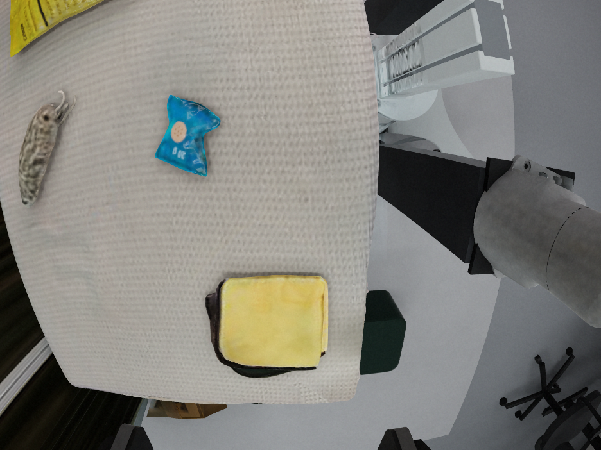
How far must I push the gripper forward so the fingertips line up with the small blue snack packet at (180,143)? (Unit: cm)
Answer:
approximately 28.4cm
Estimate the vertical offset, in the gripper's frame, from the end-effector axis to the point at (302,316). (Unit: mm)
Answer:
down: 133mm
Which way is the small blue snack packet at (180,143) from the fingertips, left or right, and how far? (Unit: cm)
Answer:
left: 10.2cm
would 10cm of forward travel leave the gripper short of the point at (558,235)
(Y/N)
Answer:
Y
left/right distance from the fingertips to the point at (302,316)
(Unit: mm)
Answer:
right: 43mm
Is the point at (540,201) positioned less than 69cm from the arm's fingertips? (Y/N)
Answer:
Y
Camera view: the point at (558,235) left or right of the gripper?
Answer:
right
